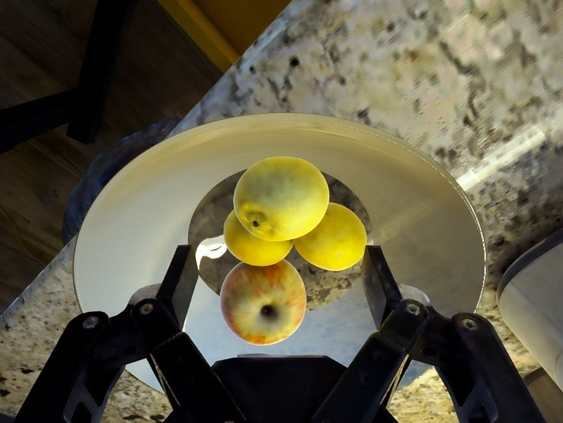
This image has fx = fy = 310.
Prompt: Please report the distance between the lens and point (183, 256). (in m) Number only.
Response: 0.144

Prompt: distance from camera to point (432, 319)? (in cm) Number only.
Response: 11.8

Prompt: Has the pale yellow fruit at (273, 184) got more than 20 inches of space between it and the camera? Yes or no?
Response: No

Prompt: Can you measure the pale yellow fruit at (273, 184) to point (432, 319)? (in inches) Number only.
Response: 4.6

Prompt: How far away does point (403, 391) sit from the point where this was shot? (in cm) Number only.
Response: 45.5

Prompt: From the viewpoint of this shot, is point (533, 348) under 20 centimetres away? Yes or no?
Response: No

